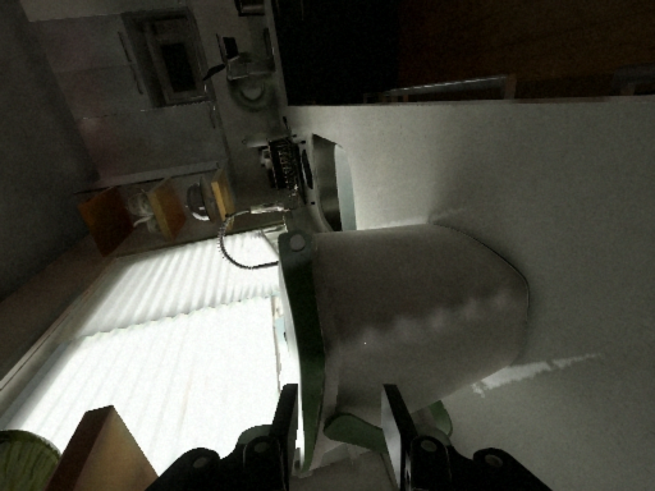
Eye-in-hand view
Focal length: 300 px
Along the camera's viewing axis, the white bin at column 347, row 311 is 0.238 metres out.
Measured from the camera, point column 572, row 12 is 1.037 metres away.
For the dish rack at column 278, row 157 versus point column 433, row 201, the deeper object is the dish rack at column 278, row 157.
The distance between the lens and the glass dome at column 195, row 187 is 1.854 metres.
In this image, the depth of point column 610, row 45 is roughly 0.950 metres.
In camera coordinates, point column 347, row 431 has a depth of 0.225 metres.
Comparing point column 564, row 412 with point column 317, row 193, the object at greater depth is point column 317, row 193.
